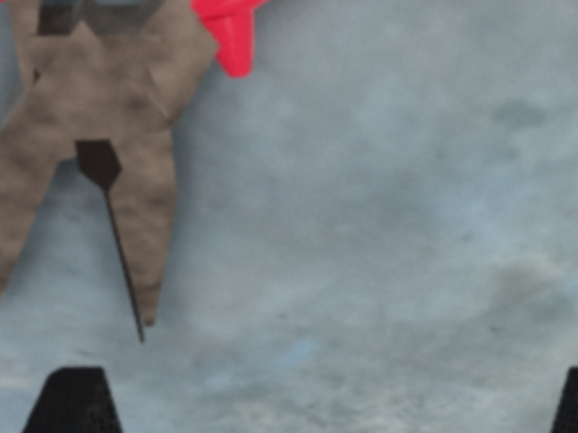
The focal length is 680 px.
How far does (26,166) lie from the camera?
108mm

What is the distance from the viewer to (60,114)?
0.102 m

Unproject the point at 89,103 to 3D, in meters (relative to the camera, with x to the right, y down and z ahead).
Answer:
(-0.029, -0.016, 0.101)

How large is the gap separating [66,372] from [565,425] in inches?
2.96

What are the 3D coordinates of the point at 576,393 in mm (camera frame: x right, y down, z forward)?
(41, 25, 93)

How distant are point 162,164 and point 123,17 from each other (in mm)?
24

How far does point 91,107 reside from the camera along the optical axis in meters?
0.102

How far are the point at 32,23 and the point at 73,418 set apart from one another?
2.08 inches

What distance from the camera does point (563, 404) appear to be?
99mm

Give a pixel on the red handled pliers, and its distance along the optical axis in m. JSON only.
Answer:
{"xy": [66, 96], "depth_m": 0.100}

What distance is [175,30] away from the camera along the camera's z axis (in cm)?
9.6

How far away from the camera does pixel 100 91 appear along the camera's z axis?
0.100 meters

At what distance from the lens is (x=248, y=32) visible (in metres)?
0.099

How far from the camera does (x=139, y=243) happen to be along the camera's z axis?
0.125 metres
